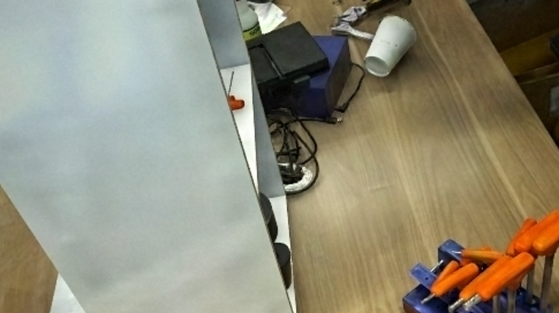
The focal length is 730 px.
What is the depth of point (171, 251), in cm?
98.2
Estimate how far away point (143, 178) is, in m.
0.883
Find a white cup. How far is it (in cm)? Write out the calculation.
Location: (392, 43)
Endpoints: (379, 75), (403, 18)
Span in pixels = sqrt((403 - 379)**2 + (75 - 18)**2) = 62 px
Actual span ~ 12.8 cm
Distance = focal length * actual span / span in pixels = 730 * 12.8 / 62 = 150.7 cm
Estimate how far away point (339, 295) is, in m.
1.191
